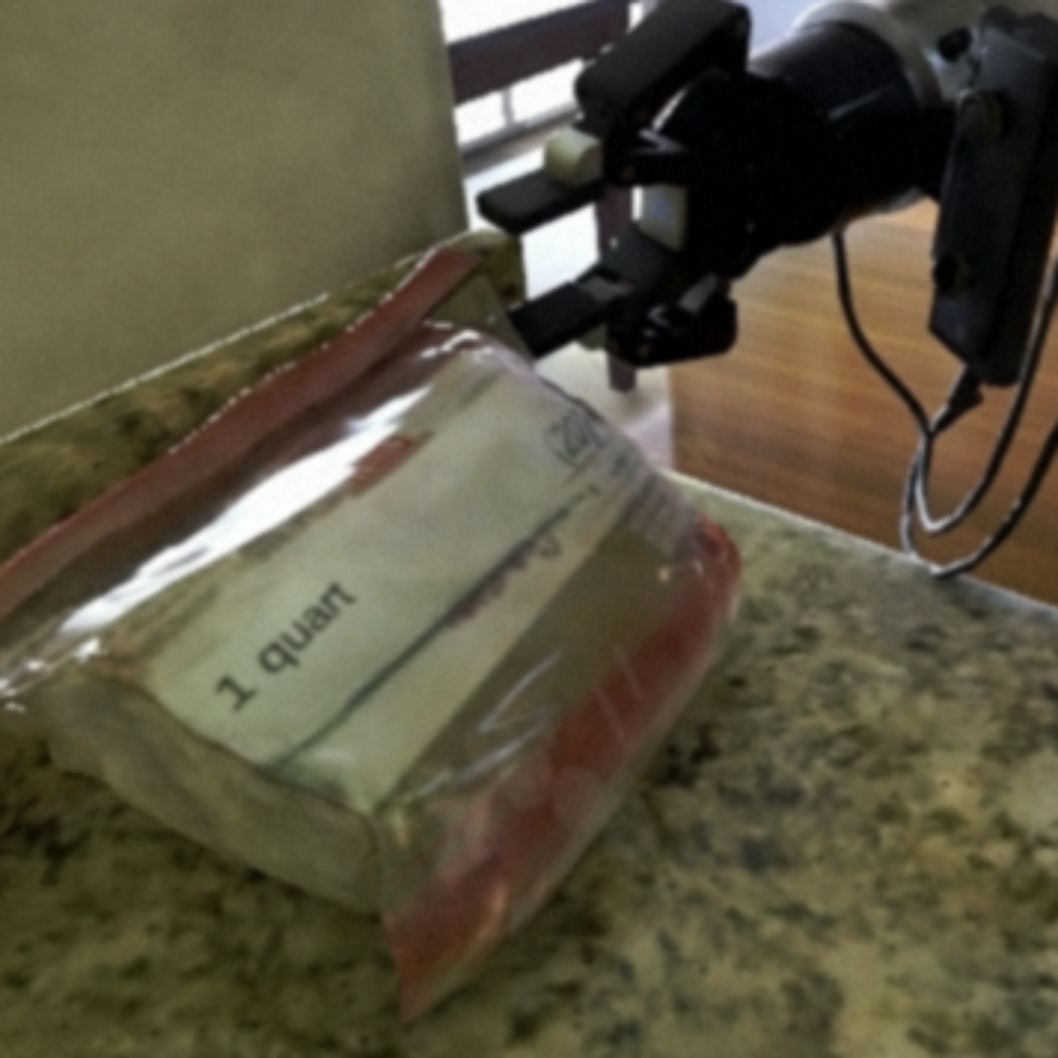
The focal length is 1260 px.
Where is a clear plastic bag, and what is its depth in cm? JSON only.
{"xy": [426, 655], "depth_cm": 30.4}
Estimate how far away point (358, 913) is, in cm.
31.7
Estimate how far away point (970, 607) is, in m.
0.410
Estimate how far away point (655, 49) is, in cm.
40.2
